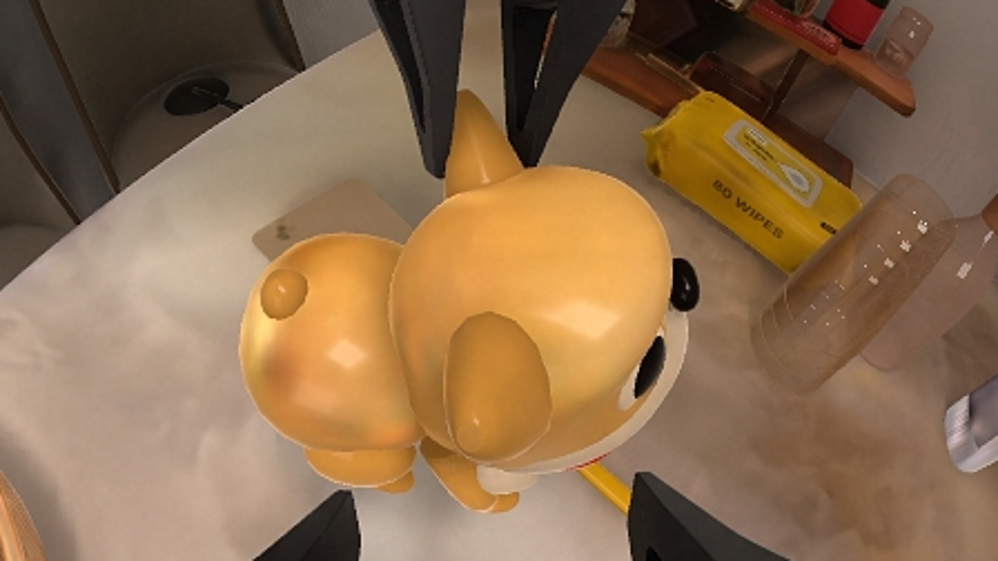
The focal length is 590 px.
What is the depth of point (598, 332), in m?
0.147
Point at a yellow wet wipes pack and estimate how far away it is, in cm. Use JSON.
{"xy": [771, 197], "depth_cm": 43.8}
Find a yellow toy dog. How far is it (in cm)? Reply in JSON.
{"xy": [531, 346], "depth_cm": 14.6}
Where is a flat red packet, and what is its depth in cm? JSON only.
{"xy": [760, 7], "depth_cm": 46.9}
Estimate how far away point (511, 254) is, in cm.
15.5
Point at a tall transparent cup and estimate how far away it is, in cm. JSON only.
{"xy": [818, 297], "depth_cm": 34.9}
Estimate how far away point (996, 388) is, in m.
0.353
